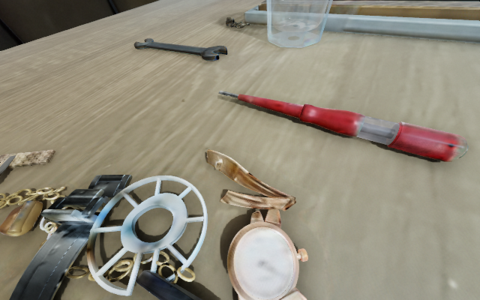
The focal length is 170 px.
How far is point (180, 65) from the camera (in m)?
0.179
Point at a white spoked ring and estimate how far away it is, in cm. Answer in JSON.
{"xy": [157, 202], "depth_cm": 7.5}
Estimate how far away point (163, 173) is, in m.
0.093
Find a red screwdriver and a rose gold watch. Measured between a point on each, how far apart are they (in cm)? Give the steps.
Red screwdriver: pixel (448, 145), depth ≈ 7.6 cm
Rose gold watch: pixel (268, 271), depth ≈ 5.5 cm
Offset across the image ≈ 9.3 cm
Depth offset = 7.6 - 5.5 = 2.1 cm
Total distance = sqrt(offset across the image^2 + depth offset^2) = sqrt(9.3^2 + 2.1^2) = 9.5 cm
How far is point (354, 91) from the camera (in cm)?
12.7
